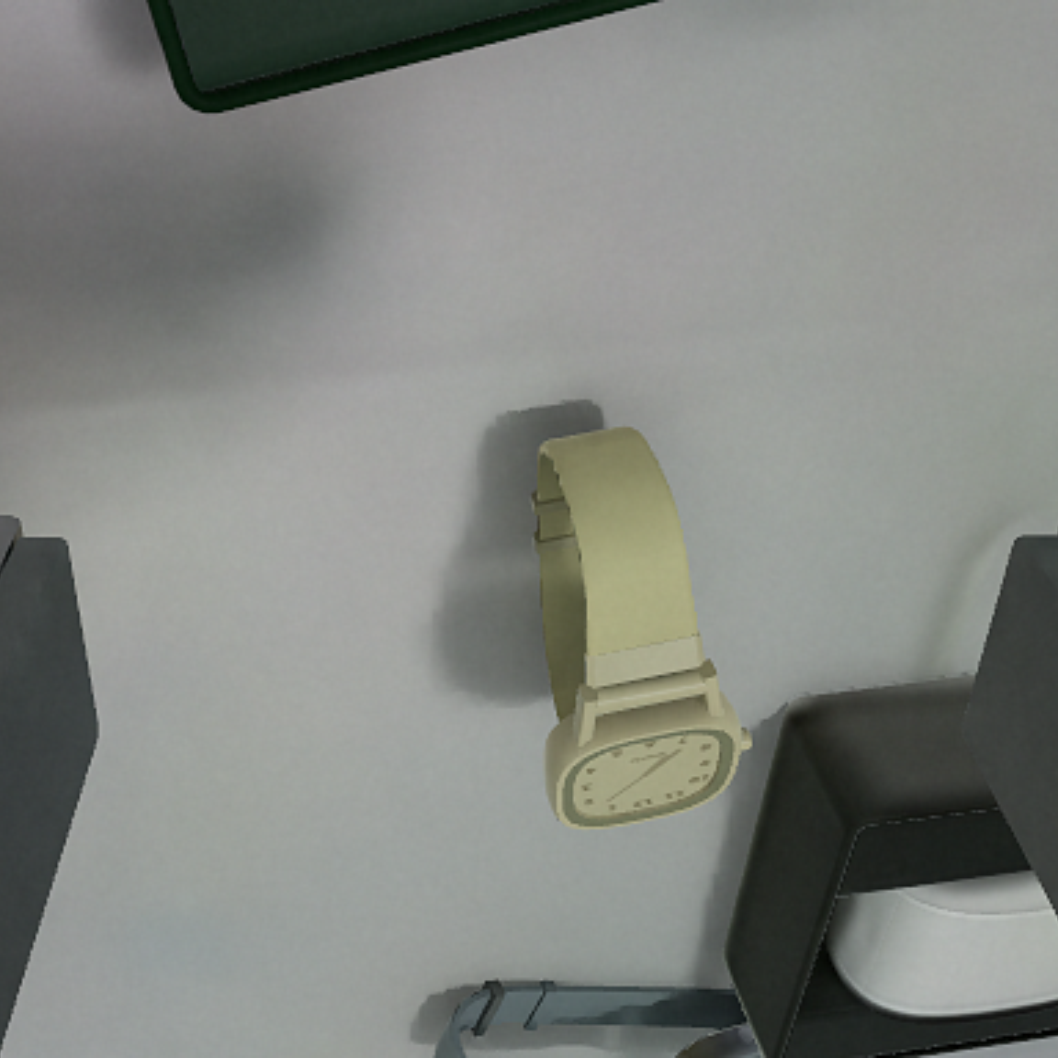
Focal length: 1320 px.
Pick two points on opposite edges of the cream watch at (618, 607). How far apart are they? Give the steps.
Physical size ~ 7.2 cm
Edge pixels: (585, 433), (658, 818)
Size in pixels = sqrt((658 - 585)**2 + (818 - 433)**2) = 392 px
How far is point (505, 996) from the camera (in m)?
0.352
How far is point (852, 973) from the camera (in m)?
0.319
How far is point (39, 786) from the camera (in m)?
0.081
